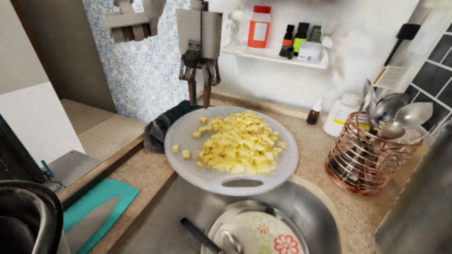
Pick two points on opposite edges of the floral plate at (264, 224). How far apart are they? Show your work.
Actual size ≈ 19.5 cm
Edge pixels: (207, 227), (297, 227)
Size in the image = 297 − 207 = 90 px
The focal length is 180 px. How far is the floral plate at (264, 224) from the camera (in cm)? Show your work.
Depth = focal length × actual size ÷ size in the image = 180 × 19.5 ÷ 90 = 39.0 cm
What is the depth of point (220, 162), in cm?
36.1
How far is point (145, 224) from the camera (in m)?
0.308
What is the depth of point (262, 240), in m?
0.373
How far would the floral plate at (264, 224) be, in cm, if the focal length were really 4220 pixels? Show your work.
Depth = focal length × actual size ÷ size in the image = 4220 × 19.5 ÷ 90 = 914.3 cm
